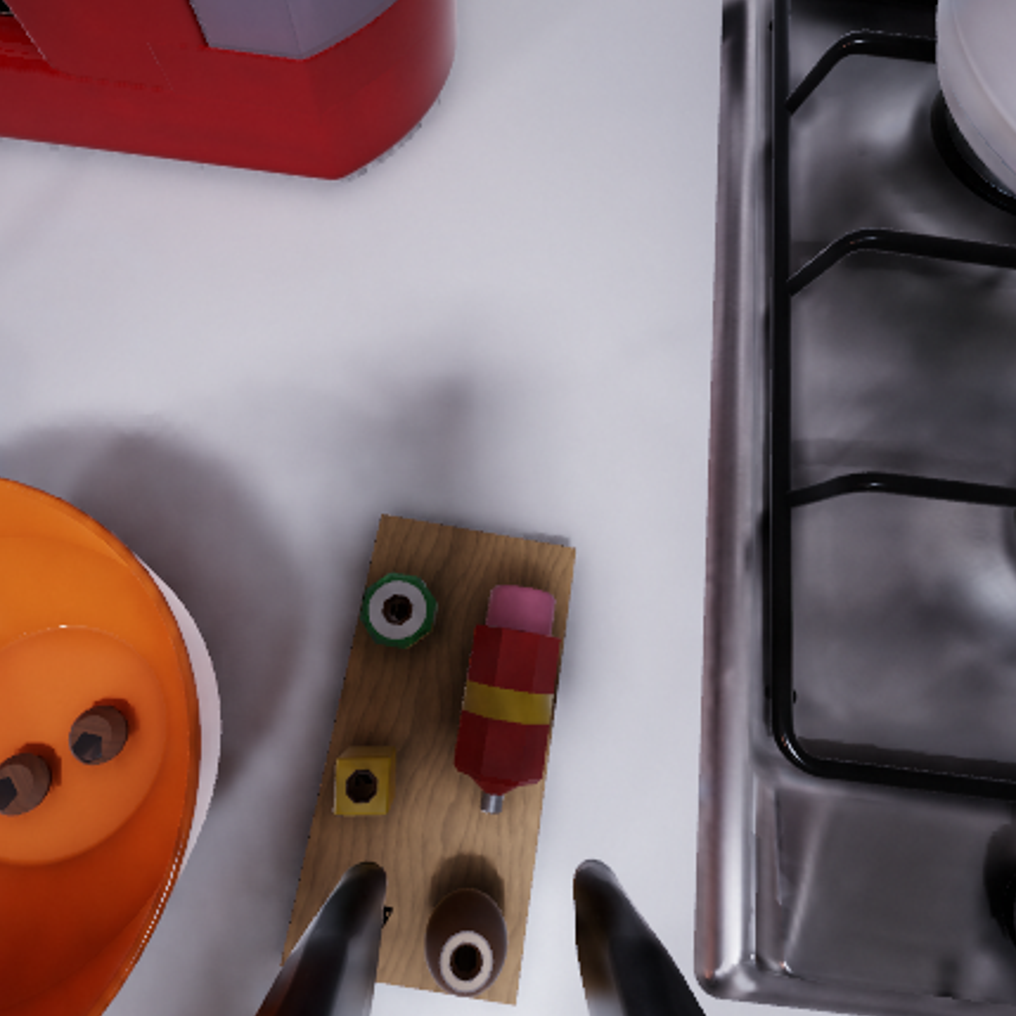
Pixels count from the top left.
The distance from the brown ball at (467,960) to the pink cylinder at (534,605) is 107 mm.
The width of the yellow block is 18 mm.
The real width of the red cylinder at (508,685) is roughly 28 mm.
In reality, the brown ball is 24 mm wide.
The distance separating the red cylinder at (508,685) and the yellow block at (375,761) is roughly 49 mm.
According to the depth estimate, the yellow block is 154 mm from the camera.
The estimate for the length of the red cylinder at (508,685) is 57 mm.
